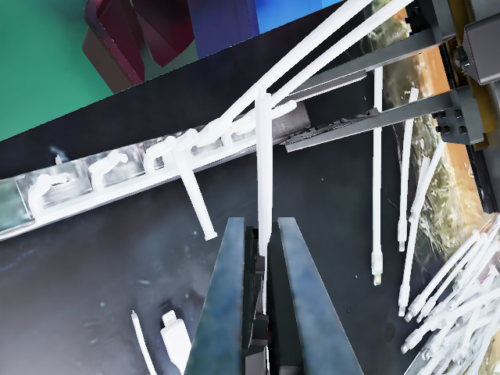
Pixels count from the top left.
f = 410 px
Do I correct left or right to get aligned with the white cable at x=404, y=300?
right
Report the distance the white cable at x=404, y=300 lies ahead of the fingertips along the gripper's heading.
roughly 18 centimetres
